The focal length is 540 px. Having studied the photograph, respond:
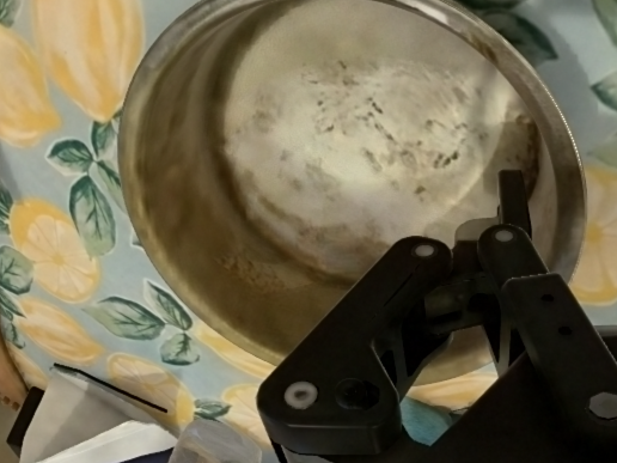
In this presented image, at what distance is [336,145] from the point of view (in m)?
0.220

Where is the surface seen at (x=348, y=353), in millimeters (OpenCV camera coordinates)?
(6, 21, 93)

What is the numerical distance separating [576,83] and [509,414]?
149 millimetres

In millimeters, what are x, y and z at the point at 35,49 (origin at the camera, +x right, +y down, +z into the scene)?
(-143, -84, 243)

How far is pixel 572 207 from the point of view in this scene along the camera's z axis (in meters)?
0.149

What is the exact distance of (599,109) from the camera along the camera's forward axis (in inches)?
7.13

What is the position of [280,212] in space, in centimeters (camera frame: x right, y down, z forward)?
(-1.3, -0.9, 24.9)

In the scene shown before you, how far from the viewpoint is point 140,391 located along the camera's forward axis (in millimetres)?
390

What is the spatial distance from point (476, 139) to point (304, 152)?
0.072 metres

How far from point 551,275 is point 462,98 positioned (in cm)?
11.5

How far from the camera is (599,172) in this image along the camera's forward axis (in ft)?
0.643

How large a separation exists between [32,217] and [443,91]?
0.845ft

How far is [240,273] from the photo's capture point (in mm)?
241

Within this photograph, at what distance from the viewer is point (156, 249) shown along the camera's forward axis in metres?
0.211

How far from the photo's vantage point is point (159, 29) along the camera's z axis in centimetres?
21.7

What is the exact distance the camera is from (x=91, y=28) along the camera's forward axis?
0.227m
